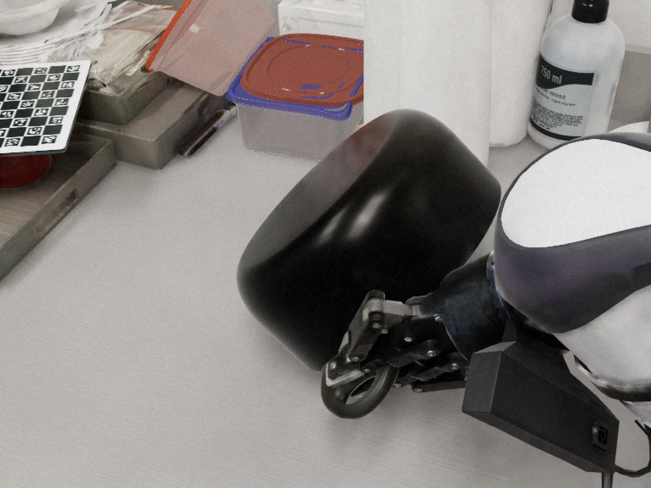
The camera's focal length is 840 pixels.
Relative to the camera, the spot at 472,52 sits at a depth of 908 mm.
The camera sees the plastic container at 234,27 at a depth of 1036 mm.
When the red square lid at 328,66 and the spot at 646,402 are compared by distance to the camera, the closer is the spot at 646,402.
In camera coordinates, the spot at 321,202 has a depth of 692 mm.
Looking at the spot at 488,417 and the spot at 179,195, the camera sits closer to the spot at 488,417.
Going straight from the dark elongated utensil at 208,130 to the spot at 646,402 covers 792 mm.
